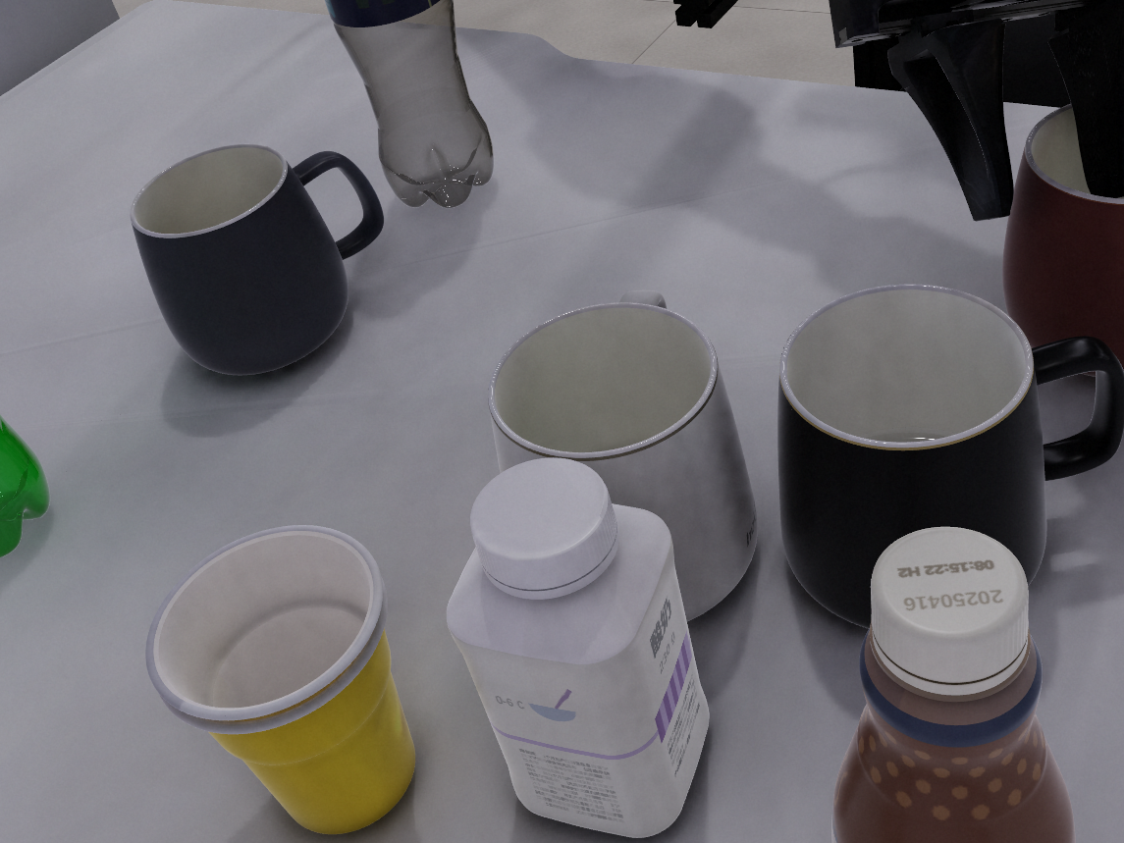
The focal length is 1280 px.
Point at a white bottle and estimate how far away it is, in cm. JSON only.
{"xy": [578, 672], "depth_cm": 35.1}
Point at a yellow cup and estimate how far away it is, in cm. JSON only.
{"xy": [264, 654], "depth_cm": 43.8}
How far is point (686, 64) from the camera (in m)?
2.287
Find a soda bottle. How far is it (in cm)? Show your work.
Position in the image: (406, 82)
Edge pixels: (356, 67), (456, 39)
Apparent size = √((456 − 356)² + (67 − 39)²) = 104 px
Physical size ≈ 5.4 cm
Distance = focal length × physical size ÷ apparent size = 1280 × 5.4 ÷ 104 = 66.5 cm
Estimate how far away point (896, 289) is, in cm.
45.0
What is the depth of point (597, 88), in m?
0.796
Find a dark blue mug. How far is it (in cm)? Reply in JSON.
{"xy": [281, 283], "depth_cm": 60.6}
